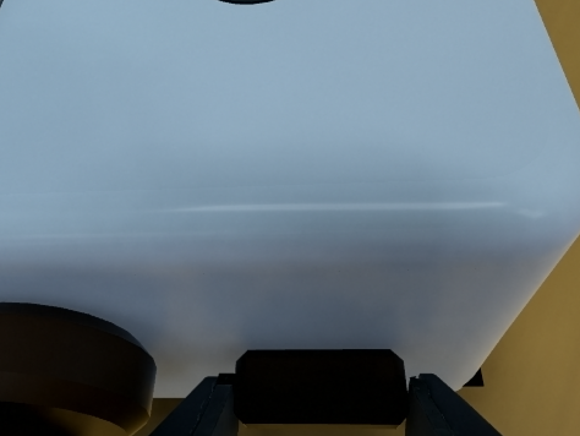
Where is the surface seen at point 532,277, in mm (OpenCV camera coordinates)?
(32, 8, 77)

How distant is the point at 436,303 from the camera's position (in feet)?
0.265

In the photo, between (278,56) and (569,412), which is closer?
(278,56)

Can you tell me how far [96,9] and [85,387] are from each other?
0.060 metres

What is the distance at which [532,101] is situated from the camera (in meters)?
0.074

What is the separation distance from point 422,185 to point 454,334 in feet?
0.111

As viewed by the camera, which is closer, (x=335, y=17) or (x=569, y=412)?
(x=335, y=17)

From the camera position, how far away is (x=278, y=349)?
97 mm

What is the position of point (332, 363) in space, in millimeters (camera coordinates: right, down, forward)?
(7, 24, 93)

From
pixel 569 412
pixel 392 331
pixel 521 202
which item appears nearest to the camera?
pixel 521 202

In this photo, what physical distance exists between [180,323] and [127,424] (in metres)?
0.017

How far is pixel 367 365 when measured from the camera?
0.092 metres

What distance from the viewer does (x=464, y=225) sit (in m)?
0.067

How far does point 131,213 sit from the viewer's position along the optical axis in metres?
0.069

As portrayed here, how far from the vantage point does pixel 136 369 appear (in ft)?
0.282

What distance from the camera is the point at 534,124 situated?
0.237ft

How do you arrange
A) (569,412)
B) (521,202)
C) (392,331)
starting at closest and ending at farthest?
(521,202), (392,331), (569,412)

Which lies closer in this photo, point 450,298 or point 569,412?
point 450,298

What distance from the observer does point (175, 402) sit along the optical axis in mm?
137

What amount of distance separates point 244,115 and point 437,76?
2.7 centimetres

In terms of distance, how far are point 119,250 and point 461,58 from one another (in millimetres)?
54

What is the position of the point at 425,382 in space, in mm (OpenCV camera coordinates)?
(20, 25, 87)

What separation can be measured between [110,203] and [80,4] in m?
0.044
